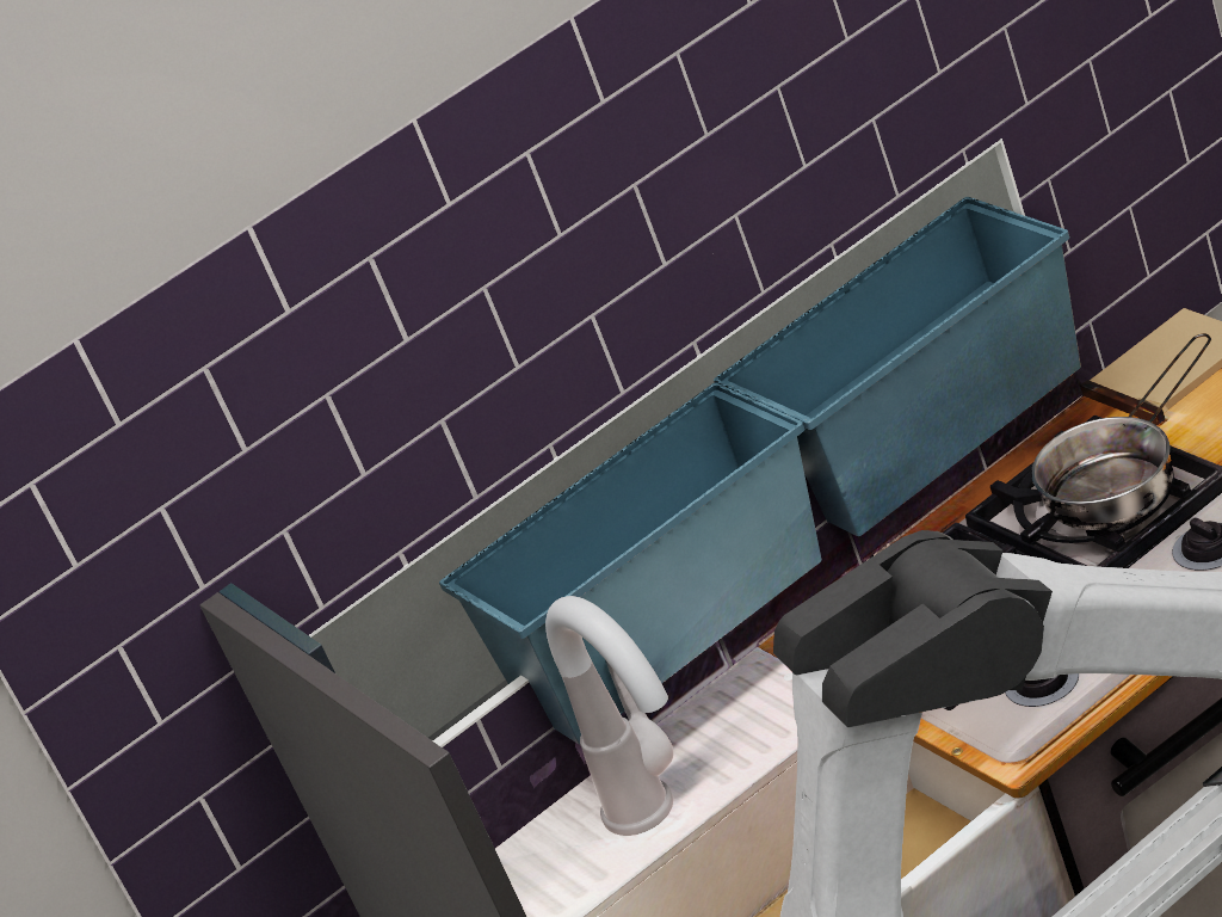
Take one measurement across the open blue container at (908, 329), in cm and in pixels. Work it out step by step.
Physical span ≈ 15.3 cm
Edges: (864, 271), (990, 436)
Span in the image = √((990 − 864)² + (436 − 271)²) = 208 px
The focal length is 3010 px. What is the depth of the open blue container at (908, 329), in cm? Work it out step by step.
Depth = focal length × physical span ÷ span in the image = 3010 × 15.3 ÷ 208 = 221.4 cm
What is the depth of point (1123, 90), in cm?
223.4
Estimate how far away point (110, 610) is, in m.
1.862
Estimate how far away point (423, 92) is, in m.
1.890
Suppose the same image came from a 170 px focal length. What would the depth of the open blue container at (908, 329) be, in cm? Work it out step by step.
Depth = focal length × physical span ÷ span in the image = 170 × 15.3 ÷ 208 = 12.5 cm
